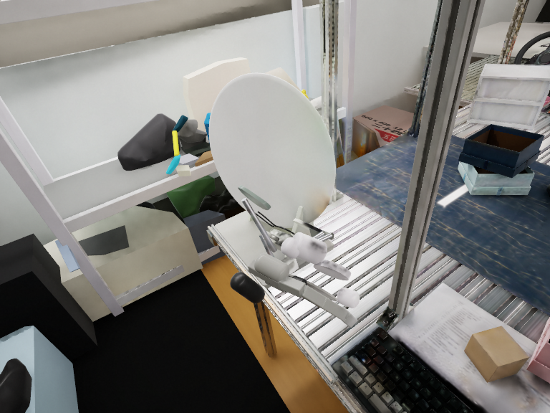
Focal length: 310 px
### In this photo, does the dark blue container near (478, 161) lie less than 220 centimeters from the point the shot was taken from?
Yes

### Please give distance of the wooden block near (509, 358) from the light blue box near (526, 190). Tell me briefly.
roughly 60.7 centimeters

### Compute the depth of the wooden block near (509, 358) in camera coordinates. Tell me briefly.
50.8 centimeters.

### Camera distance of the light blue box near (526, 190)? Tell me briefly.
Around 90.4 centimeters.

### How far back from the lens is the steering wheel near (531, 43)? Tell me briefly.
162.9 centimeters or so.

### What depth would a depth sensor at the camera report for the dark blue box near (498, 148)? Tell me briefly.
Roughly 85.5 centimeters from the viewpoint.

